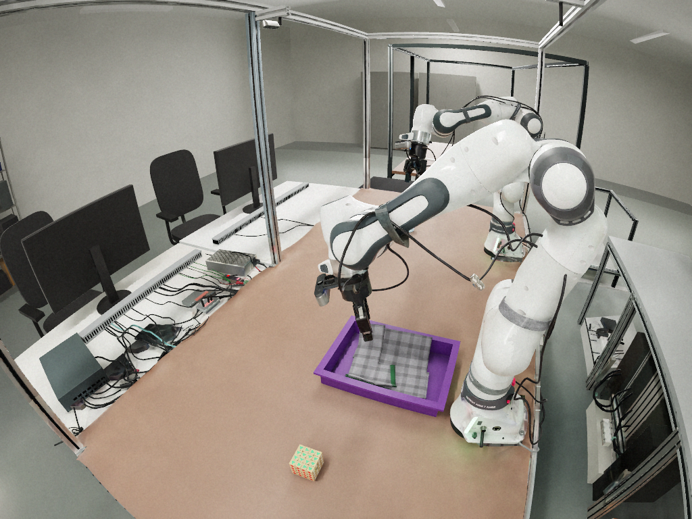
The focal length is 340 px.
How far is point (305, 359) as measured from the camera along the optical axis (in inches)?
41.84

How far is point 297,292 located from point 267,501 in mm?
862

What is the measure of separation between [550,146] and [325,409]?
83.8cm

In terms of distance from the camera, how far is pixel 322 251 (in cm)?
169.1

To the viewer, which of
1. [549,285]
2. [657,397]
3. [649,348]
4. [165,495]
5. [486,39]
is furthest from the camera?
[486,39]

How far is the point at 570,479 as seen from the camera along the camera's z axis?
3.828 ft

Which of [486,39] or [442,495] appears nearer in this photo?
[442,495]

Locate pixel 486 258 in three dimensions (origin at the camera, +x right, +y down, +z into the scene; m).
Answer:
(0.707, -0.005, 1.597)

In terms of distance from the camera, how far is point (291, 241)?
1.825 metres

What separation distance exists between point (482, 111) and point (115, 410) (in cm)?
172.5

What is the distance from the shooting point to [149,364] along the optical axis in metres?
1.025

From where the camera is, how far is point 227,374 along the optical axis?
3.275 feet

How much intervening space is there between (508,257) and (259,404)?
1286mm

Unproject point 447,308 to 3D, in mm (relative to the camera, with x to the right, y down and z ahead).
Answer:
(395, 191, 1271)

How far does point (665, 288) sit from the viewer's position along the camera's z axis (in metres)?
1.263

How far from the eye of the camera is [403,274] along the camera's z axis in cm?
149.5

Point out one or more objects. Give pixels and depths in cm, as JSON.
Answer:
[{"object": "beige puzzle cube", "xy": [309, 468], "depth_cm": 67.3}, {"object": "tub", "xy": [436, 399], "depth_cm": 89.6}]

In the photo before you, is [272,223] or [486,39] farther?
[486,39]
